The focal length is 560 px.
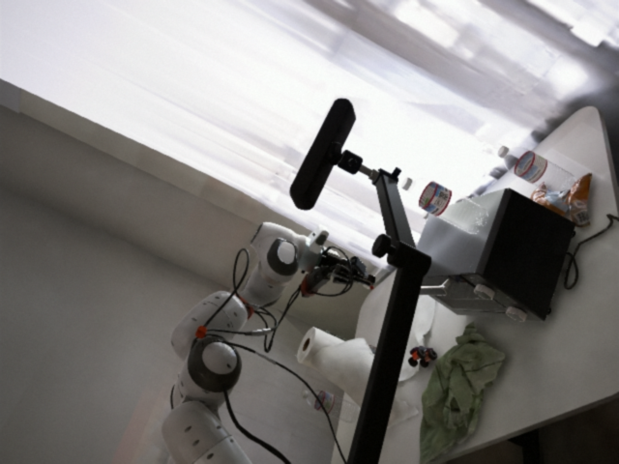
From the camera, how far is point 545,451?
204.4 cm

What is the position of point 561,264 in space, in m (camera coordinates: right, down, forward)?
(0.536, 0.069, 1.193)

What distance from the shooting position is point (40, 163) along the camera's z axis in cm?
220.9

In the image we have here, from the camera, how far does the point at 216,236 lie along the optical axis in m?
2.321

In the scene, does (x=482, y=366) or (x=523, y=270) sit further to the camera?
(x=482, y=366)

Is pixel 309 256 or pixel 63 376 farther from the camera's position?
pixel 63 376

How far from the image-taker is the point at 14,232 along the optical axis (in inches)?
90.10

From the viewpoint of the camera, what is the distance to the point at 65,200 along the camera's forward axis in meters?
2.351

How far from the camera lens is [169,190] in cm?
217.0

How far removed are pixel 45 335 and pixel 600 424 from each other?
2007 mm

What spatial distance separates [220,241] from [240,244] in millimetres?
88

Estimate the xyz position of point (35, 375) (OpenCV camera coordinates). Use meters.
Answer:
(-0.999, 0.524, 2.043)

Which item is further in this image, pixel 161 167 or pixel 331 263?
pixel 161 167

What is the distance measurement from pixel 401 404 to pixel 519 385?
0.468 meters

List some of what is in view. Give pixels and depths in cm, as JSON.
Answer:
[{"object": "green cloth", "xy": [452, 424], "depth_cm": 128.1}, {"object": "orange snack bag", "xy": [579, 188], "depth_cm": 124.8}, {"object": "white paper towel roll", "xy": [328, 350], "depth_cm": 165.3}, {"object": "black power cord", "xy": [614, 217], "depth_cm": 111.9}, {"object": "water bottle", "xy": [428, 197], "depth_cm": 116.6}]

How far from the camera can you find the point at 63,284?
7.423 feet

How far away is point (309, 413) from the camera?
2427 millimetres

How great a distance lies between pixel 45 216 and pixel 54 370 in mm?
681
